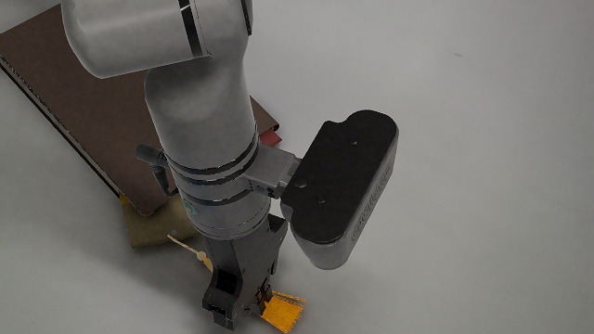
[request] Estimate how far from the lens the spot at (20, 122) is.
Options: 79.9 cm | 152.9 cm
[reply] 79.9 cm
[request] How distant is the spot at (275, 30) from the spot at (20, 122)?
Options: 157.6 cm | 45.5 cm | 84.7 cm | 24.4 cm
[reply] 24.4 cm
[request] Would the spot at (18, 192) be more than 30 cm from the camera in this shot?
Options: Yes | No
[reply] Yes
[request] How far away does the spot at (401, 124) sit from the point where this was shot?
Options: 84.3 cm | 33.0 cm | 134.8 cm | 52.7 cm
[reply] 84.3 cm
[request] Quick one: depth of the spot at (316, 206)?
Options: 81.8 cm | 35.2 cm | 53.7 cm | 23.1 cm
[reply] 53.7 cm
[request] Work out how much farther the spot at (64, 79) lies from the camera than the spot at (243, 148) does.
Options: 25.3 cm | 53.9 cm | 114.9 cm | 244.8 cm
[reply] 25.3 cm
